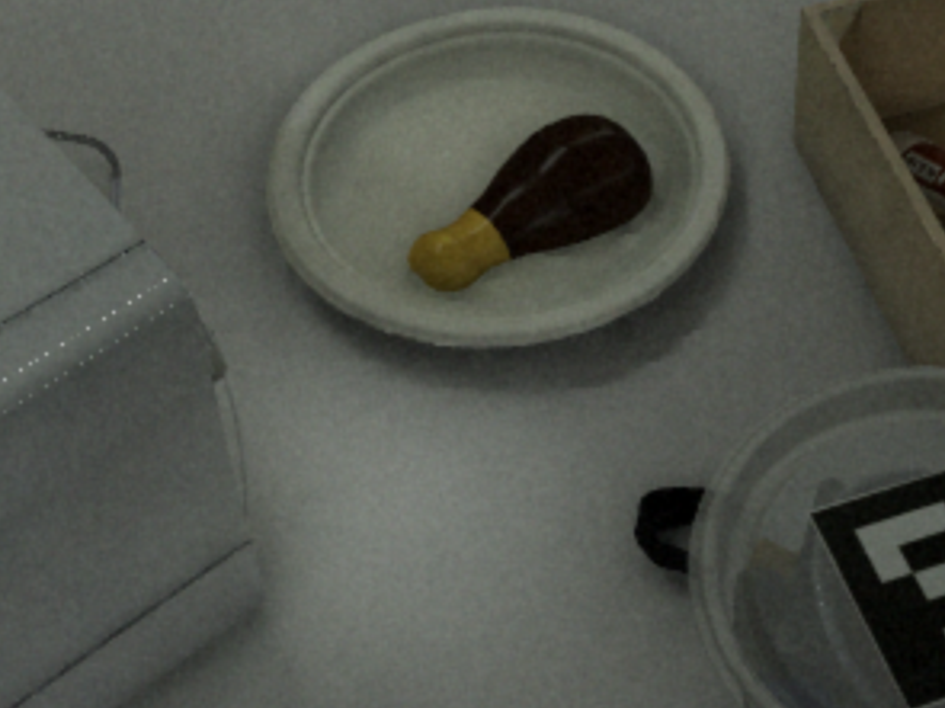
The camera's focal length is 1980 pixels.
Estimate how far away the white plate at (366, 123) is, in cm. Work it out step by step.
Actual size: about 15.1 cm
Opposite edges: (265, 177), (730, 177)
Apparent size = 730 - 265 = 465 px
Depth = focal length * actual size / apparent size = 1980 * 15.1 / 465 = 64.3 cm
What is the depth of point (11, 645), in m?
0.488
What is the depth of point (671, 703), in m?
0.527
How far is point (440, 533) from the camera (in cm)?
56.8
